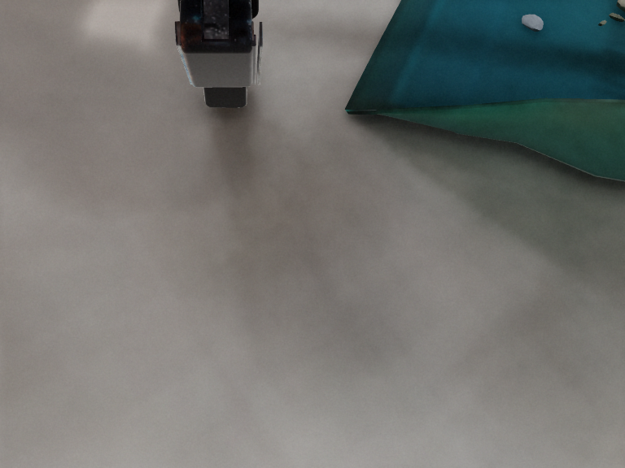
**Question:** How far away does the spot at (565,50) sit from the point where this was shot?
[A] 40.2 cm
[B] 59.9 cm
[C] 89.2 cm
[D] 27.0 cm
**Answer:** A

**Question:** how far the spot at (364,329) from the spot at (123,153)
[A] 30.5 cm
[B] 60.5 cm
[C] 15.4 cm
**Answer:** C

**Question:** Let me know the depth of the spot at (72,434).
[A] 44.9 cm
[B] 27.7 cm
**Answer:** B

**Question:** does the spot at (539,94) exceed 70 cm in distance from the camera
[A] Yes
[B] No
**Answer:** B

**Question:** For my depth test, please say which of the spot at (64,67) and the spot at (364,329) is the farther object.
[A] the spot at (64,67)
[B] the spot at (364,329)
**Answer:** A

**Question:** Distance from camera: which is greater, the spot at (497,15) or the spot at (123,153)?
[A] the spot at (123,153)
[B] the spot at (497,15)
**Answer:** B

